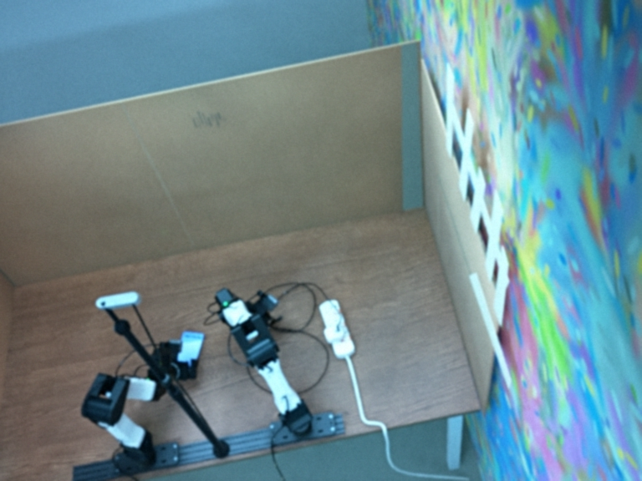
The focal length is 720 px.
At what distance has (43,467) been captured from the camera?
2.30m

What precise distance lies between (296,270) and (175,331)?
473mm

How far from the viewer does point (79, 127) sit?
83.05 inches

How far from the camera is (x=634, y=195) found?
0.85m

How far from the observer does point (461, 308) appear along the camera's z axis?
88.91 inches

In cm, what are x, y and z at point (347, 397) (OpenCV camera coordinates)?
(8.3, 49.9, 229.2)

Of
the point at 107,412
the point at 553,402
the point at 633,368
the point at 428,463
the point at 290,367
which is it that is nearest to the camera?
the point at 633,368

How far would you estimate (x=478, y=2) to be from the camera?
140.7 centimetres

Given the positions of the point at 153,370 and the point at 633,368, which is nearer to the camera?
the point at 633,368

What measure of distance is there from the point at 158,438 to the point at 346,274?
0.83 metres

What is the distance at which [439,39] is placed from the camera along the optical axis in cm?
190.1

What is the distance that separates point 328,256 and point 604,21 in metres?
1.81

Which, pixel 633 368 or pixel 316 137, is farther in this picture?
pixel 316 137

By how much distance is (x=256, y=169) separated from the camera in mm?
2370

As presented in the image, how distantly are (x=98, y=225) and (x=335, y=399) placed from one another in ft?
3.29

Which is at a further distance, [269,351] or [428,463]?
[428,463]

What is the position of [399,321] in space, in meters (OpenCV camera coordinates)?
(0.261, 0.269, 2.417)

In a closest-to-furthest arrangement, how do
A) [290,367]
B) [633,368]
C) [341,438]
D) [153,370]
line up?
[633,368] → [153,370] → [341,438] → [290,367]

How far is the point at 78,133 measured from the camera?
6.981ft

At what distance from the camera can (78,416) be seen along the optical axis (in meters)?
2.38

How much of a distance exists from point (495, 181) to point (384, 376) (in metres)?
0.95

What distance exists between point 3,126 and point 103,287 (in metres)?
0.78

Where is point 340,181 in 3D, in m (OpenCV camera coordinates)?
(0.067, -0.202, 2.479)
